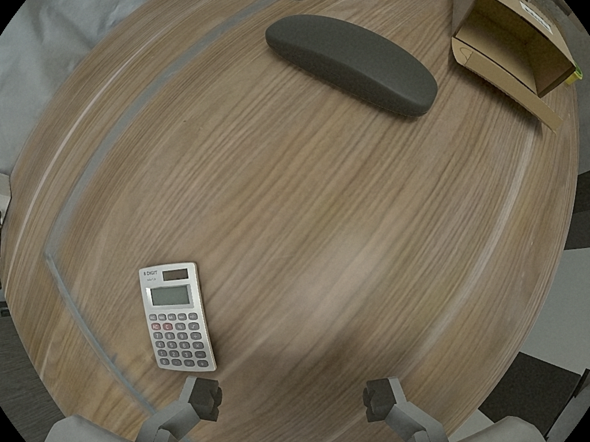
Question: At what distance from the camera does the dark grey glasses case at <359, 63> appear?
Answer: 0.146 m

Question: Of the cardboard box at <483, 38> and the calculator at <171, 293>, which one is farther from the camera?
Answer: The cardboard box

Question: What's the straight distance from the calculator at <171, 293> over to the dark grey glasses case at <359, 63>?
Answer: 0.223 m

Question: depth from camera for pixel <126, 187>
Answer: 0.183 m

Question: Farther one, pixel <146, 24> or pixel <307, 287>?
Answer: Pixel <146, 24>

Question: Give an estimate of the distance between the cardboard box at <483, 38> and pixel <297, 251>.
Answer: 0.374 m

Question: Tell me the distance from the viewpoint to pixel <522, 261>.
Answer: 0.150 m

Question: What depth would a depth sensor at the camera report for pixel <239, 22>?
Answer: 0.207 m

